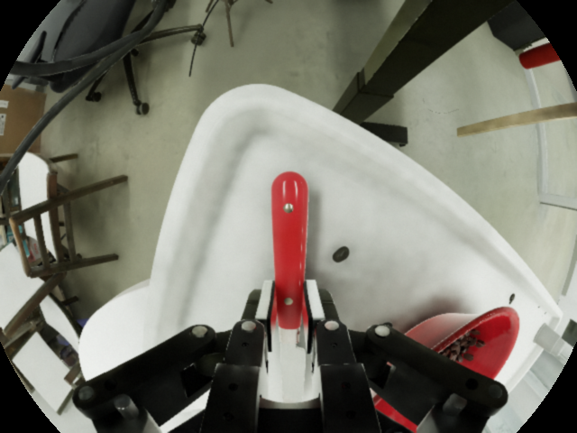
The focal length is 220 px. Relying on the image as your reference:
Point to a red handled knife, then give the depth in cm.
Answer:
(288,286), 10.6 cm

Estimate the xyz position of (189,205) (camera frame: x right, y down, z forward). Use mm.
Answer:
(-49, -6, 100)

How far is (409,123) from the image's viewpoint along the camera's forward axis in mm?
790

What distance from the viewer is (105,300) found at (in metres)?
0.968

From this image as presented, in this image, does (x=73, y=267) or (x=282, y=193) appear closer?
(x=282, y=193)

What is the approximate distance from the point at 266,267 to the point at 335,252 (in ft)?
0.143

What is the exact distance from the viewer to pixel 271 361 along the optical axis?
14.6 cm

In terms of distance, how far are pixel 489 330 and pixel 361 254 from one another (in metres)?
0.152

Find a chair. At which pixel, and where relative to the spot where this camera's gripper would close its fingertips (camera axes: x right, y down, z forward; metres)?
(43,218), offset (-1.085, -0.035, 0.394)

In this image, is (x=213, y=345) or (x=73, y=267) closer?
(x=213, y=345)

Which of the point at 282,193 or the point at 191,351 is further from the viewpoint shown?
the point at 282,193

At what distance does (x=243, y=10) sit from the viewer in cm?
69.4

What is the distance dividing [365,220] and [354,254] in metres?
0.022

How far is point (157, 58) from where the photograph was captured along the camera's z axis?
733 mm

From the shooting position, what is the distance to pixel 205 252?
129mm

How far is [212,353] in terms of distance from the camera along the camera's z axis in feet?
0.204

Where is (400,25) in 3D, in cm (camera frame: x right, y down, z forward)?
(6.4, -10.9, 7.7)

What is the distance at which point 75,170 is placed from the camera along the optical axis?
0.826 m

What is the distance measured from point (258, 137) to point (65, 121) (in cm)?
168.3
